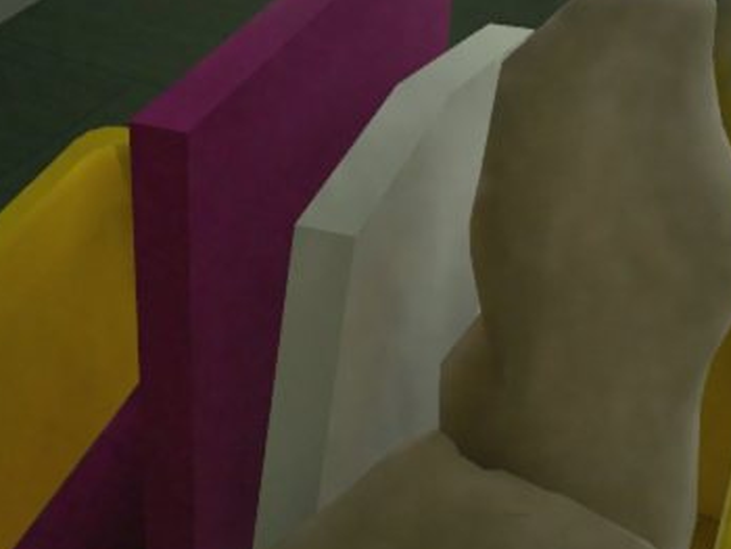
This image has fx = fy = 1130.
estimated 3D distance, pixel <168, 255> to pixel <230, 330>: 18 mm.
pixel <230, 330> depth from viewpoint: 152 mm.
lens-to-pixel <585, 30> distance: 102 mm.
